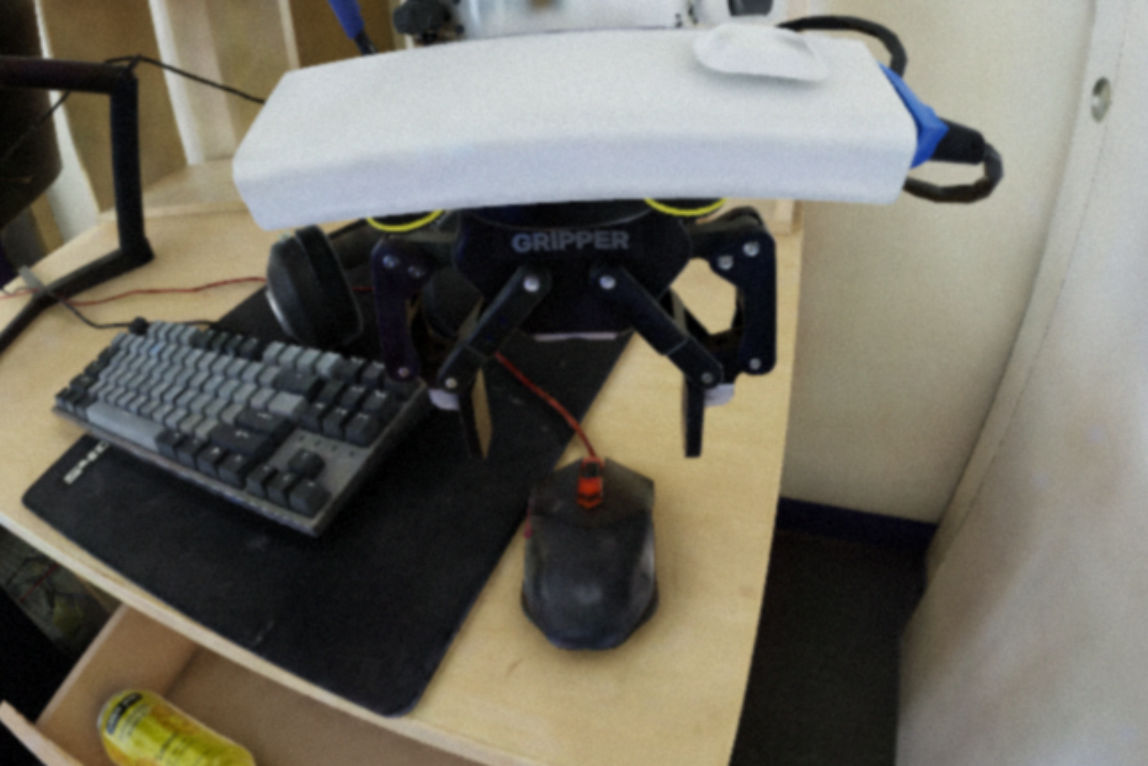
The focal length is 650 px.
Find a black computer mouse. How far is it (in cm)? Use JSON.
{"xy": [574, 592], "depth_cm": 28.8}
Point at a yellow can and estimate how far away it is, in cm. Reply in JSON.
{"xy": [178, 756], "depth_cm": 33.7}
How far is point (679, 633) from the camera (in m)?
0.301
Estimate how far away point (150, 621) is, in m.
0.422
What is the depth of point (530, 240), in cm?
21.2
